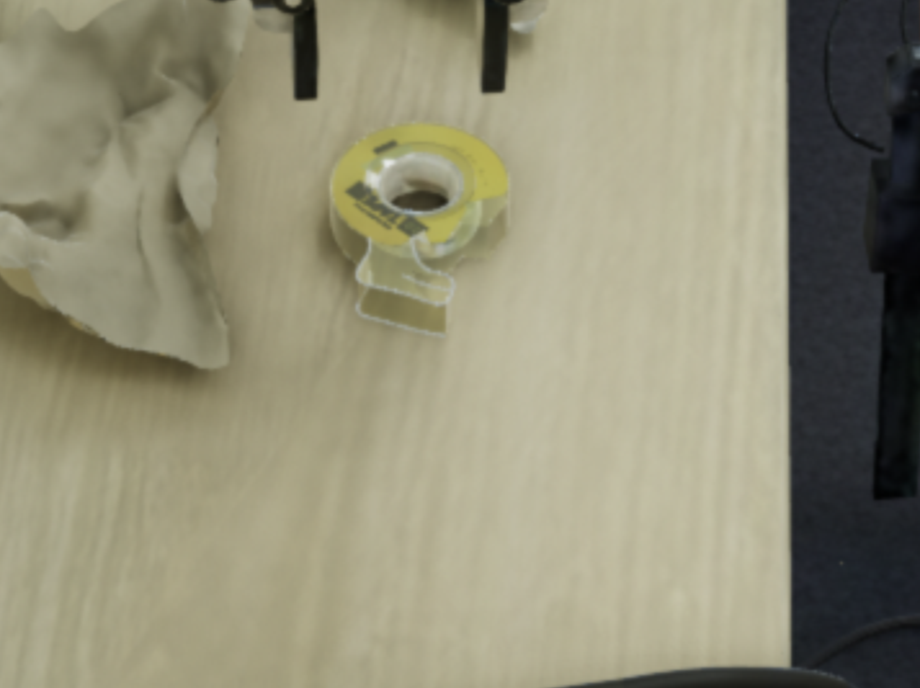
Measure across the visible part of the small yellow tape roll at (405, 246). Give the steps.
True span: about 5.4 cm
Opposite edges: (333, 229), (507, 229)
Apparent span = 507 - 333 = 174 px
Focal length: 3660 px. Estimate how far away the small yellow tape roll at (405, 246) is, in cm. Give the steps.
Distance = focal length * true span / apparent span = 3660 * 5.4 / 174 = 113.6 cm
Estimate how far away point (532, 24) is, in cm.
119.7
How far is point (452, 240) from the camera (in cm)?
113.2
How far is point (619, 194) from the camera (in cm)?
115.4
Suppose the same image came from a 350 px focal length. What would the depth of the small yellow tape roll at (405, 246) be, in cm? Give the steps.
Distance = focal length * true span / apparent span = 350 * 5.4 / 174 = 10.9 cm
